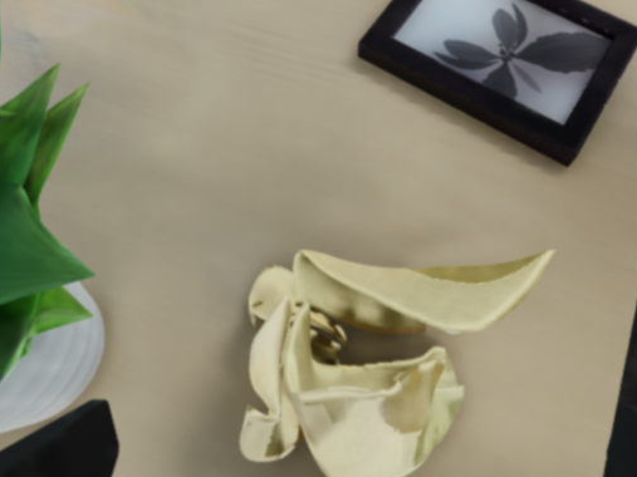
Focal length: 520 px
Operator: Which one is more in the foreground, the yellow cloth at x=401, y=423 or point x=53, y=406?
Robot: the yellow cloth at x=401, y=423
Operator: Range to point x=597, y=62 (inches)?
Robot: 13.1 inches
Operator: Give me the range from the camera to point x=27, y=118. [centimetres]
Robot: 20.8 centimetres
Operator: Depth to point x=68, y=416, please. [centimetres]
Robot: 9.6 centimetres
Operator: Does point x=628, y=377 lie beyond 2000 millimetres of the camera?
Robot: no
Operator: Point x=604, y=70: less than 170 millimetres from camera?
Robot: no
